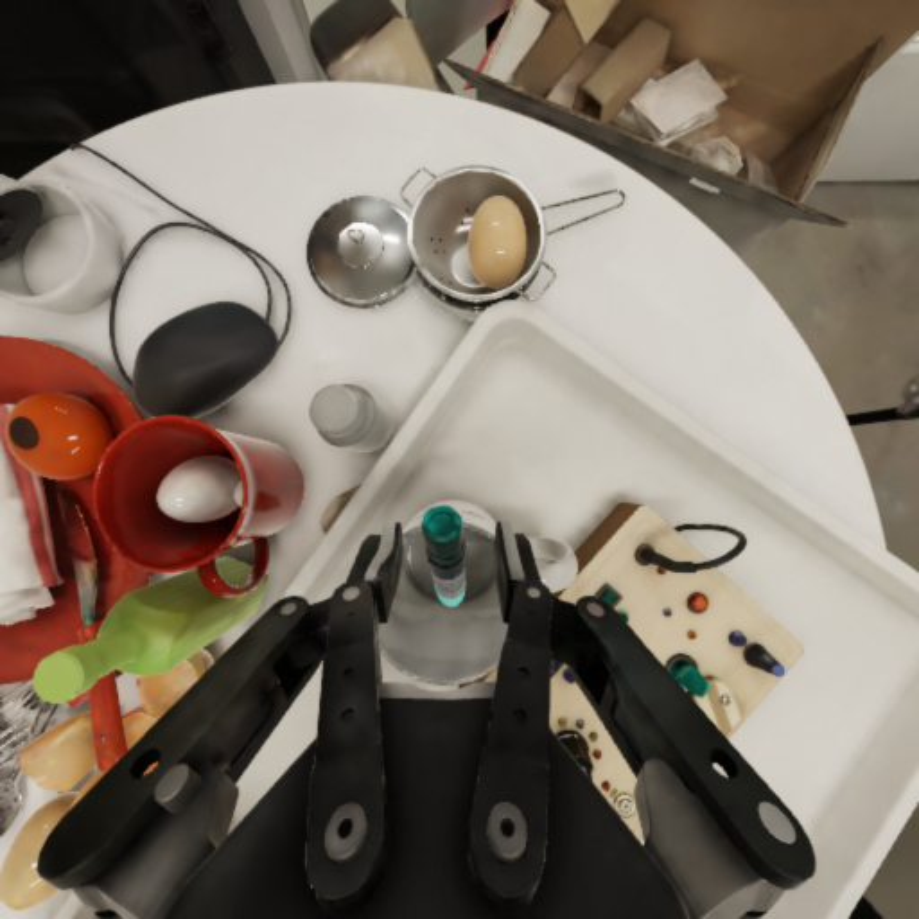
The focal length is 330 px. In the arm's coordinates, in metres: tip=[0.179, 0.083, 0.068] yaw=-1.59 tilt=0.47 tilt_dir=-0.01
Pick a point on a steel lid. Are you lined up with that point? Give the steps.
Steel lid: at (347, 268)
Spot straight below the gripper: (449, 527)
Gap right in the picture ≈ -0.086 m
Gap up in the picture ≈ 0.188 m
Picture right, in the arm's axes = (cos(yaw), sin(yaw)) = (cos(-1.59), sin(-1.59)) = (-0.019, -1.000)
Picture up, in the arm's axes = (-sin(yaw), cos(yaw)) = (1.000, -0.019)
Move = gap right × picture right + gap up × picture up = -0.086 × (-0.019, -1.000) + 0.188 × (1.000, -0.019) = (0.190, 0.082) m
New position = tip + move = (0.179, 0.083) + (0.190, 0.082) = (0.369, 0.165) m
Length of the move = √(0.190² + 0.082²) = 0.207 m
Lined up (within 0.02 m)? 0.207 ≥ 0.02, so no
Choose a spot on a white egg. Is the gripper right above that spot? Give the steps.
White egg: at (194, 480)
Spot straight below the gripper: (449, 527)
Gap right in the picture ≈ -0.165 m
Gap up in the picture ≈ 0.022 m
Picture right, in the arm's axes = (cos(yaw), sin(yaw)) = (cos(-1.59), sin(-1.59)) = (-0.019, -1.000)
Picture up, in the arm's axes = (-sin(yaw), cos(yaw)) = (1.000, -0.019)
Move = gap right × picture right + gap up × picture up = -0.165 × (-0.019, -1.000) + 0.022 × (1.000, -0.019) = (0.025, 0.165) m
New position = tip + move = (0.179, 0.083) + (0.025, 0.165) = (0.204, 0.248) m
Length of the move = √(0.025² + 0.165²) = 0.167 m
Lined up (within 0.02 m)? 0.167 ≥ 0.02, so no
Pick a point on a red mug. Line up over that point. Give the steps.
Red mug: at (277, 478)
Spot straight below the gripper: (449, 527)
Gap right in the picture ≈ -0.120 m
Gap up in the picture ≈ 0.023 m
Picture right, in the arm's axes = (cos(yaw), sin(yaw)) = (cos(-1.59), sin(-1.59)) = (-0.019, -1.000)
Picture up, in the arm's axes = (-sin(yaw), cos(yaw)) = (1.000, -0.019)
Move = gap right × picture right + gap up × picture up = -0.120 × (-0.019, -1.000) + 0.023 × (1.000, -0.019) = (0.025, 0.120) m
New position = tip + move = (0.179, 0.083) + (0.025, 0.120) = (0.204, 0.203) m
Length of the move = √(0.025² + 0.120²) = 0.123 m
Lined up to begin with (within 0.02 m)? 0.123 ≥ 0.02, so no
